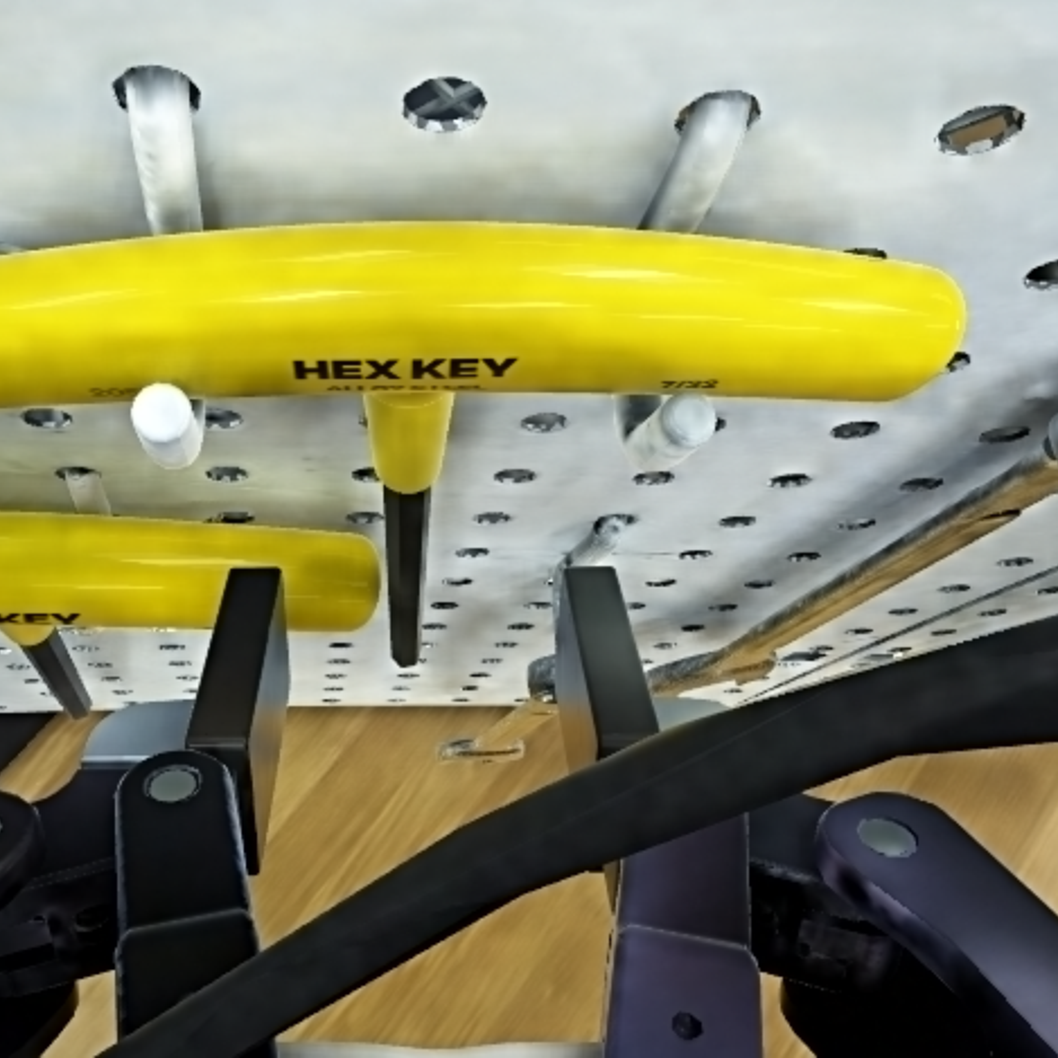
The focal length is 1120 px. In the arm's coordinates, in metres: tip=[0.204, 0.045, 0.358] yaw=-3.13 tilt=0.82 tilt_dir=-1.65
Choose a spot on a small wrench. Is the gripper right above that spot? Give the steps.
Small wrench: pixel (529, 716)
Spot straight below the gripper: (344, 773)
Offset right in the picture ≈ 0.042 m
Offset up in the picture ≈ 0.004 m
Picture right, in the arm's axes = (cos(yaw), sin(yaw)) = (cos(-3.13), sin(-3.13)) = (-1.000, -0.012)
Picture up, in the arm's axes = (-sin(yaw), cos(yaw)) = (0.012, -1.000)
Move = offset right · picture right + offset up · picture up = 0.042 · (-1.000, -0.012) + 0.004 · (0.012, -1.000) = (-0.042, -0.005) m
New position = tip + move = (0.204, 0.045) + (-0.042, -0.005) = (0.162, 0.040) m
Length of the move = √((-0.042)² + (-0.005)²) = 0.042 m
Lined up (within 0.02 m)? 0.042 ≥ 0.02, so no
